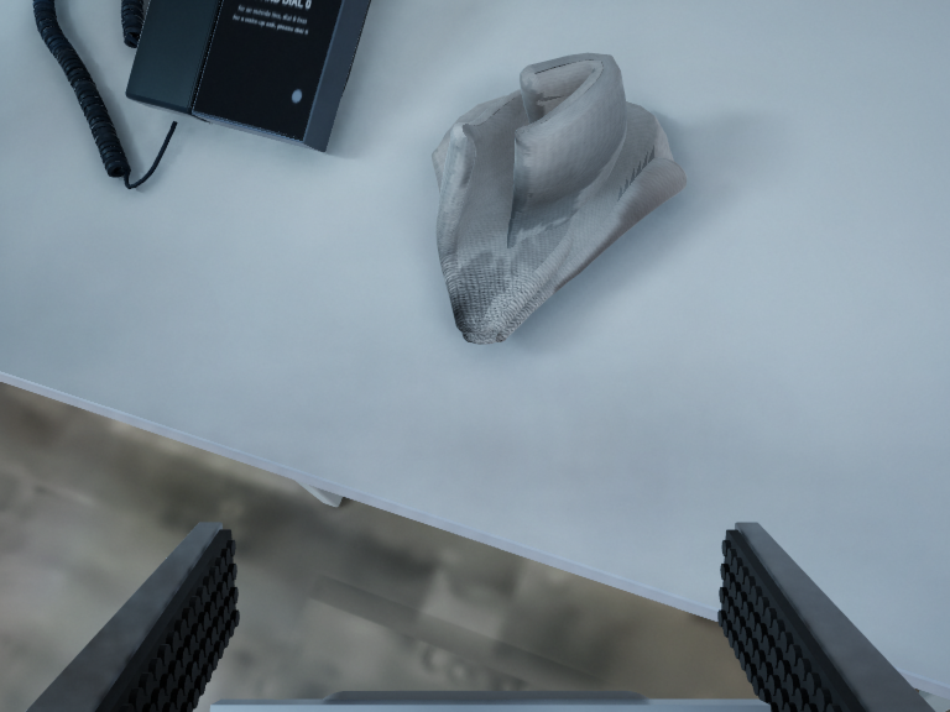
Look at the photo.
(1) Of the grey cloth and the black telephone at [175, 32], which sits deeper in the scene?
Solution: the black telephone
(2) how wide is the grey cloth, more than 5 centimetres?
Solution: yes
(3) Give the depth of the black coiled phone cord at [72, 67] relative to the camera.
Solution: around 54.0 centimetres
(4) Can you measure the black coiled phone cord at [72, 67] to the black telephone at [175, 32]?
Solution: around 9.3 centimetres
